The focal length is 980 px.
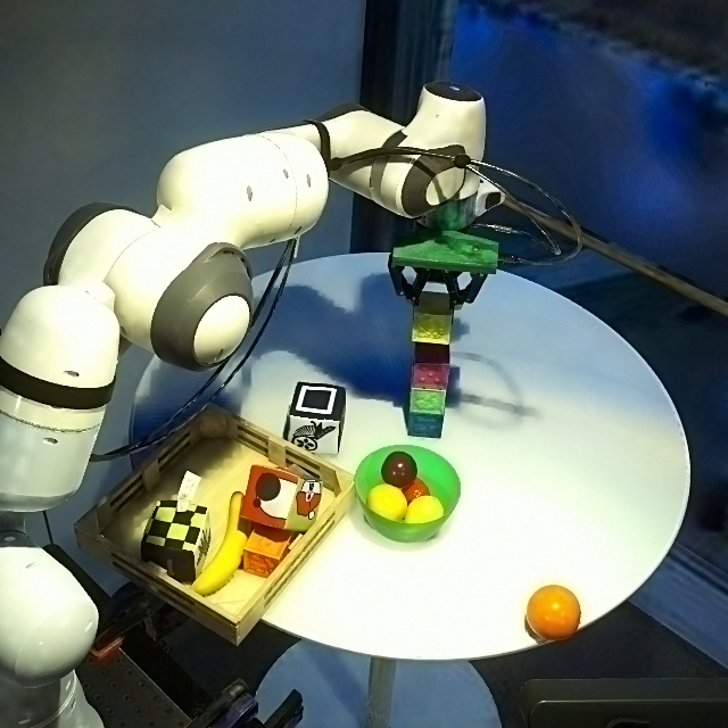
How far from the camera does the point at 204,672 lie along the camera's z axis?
7.963 feet

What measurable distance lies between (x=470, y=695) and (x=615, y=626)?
1.517 feet

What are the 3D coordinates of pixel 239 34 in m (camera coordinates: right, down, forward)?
(-0.245, -0.647, 1.921)

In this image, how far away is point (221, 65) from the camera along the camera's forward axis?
192.7 cm

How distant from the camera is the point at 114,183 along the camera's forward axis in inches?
74.22

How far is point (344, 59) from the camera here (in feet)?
7.197

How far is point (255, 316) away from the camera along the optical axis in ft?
4.105

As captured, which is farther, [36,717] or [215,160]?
[36,717]

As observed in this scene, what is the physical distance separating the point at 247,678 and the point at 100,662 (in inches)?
47.32

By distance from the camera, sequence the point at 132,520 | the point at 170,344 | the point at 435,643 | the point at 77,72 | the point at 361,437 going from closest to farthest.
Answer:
1. the point at 170,344
2. the point at 435,643
3. the point at 132,520
4. the point at 361,437
5. the point at 77,72

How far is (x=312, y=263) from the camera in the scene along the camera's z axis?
1.926 m

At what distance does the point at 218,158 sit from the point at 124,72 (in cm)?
97.7

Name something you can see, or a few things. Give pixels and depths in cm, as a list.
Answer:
- orange ball (546,613): 127.8 cm
- yellow-green block (438,330): 140.3 cm
- green block (429,402): 154.0 cm

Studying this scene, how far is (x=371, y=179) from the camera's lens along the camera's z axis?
1.166 m

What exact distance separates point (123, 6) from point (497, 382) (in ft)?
3.029

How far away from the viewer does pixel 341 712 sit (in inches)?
92.67

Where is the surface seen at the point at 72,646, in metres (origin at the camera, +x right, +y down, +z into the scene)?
(-0.263, 0.254, 0.879)

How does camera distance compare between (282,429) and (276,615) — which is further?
(282,429)
